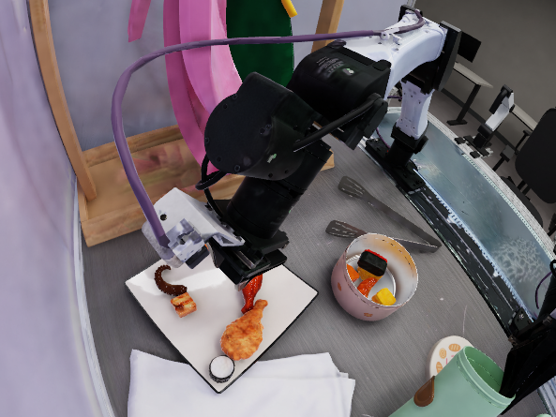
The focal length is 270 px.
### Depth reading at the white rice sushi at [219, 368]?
About 29.5 cm

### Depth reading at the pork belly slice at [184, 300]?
About 36.1 cm

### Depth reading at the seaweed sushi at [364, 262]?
About 42.6 cm

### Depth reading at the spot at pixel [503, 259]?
About 55.6 cm

